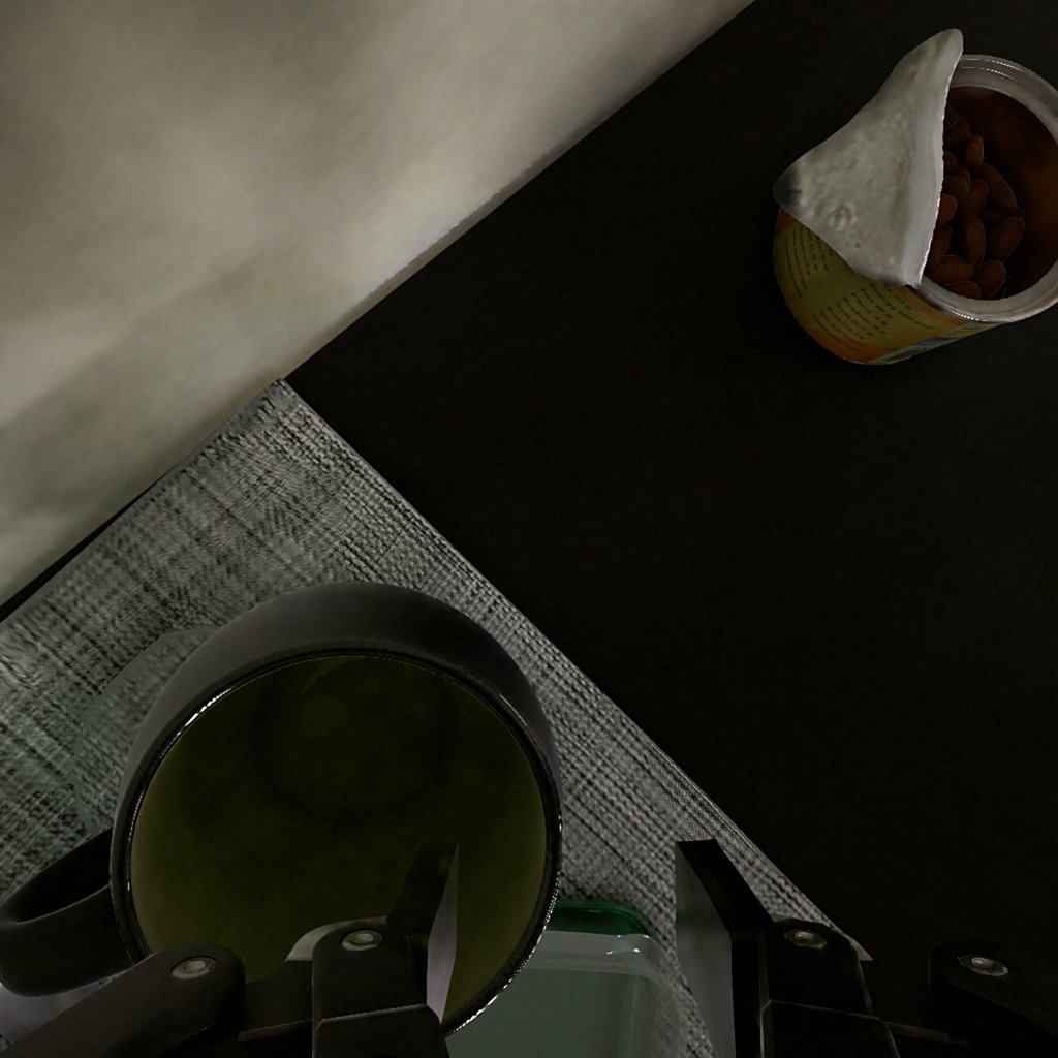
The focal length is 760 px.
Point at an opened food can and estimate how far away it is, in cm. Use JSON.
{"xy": [828, 208], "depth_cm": 23.8}
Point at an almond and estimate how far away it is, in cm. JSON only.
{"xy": [1007, 229], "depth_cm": 26.8}
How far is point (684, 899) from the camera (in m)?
0.13
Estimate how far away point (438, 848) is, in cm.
13.4
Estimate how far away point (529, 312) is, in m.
0.28
